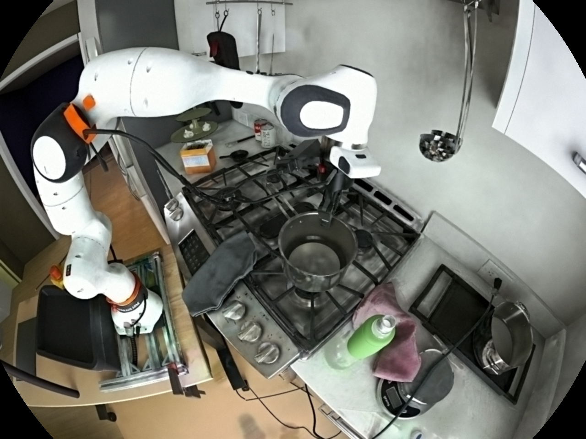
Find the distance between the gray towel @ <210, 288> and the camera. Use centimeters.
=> It's roughly 57.7 centimetres from the lens.
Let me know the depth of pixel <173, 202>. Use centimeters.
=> It's 79.0 centimetres away.
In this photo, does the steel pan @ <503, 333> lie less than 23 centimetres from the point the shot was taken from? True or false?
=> false
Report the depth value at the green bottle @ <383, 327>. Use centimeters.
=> About 32.6 centimetres.
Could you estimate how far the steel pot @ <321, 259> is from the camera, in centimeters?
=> I'd say 55.1 centimetres.
